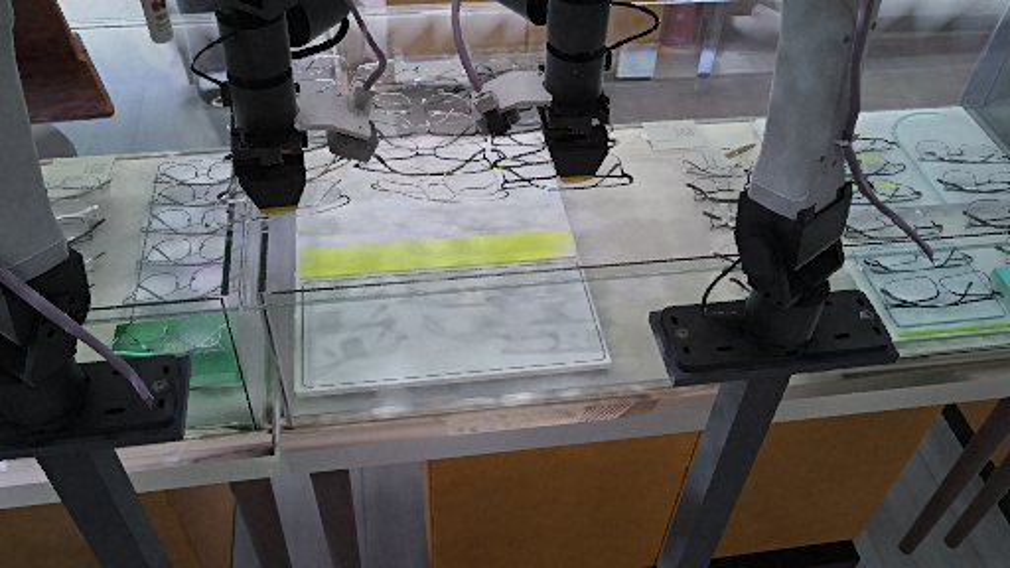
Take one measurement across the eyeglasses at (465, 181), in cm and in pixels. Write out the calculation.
Actual size: about 5.7 cm
Edge pixels: (445, 181), (499, 181)
Apparent size = 499 - 445 = 54 px
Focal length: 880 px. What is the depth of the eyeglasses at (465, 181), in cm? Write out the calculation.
Distance from the camera = focal length * actual size / apparent size = 880 * 5.7 / 54 = 92.9 cm
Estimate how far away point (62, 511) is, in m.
1.16
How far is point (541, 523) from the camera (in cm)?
139.2
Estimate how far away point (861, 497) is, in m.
1.51
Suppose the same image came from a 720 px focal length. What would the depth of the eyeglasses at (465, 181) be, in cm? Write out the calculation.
Distance from the camera = focal length * actual size / apparent size = 720 * 5.7 / 54 = 76.0 cm
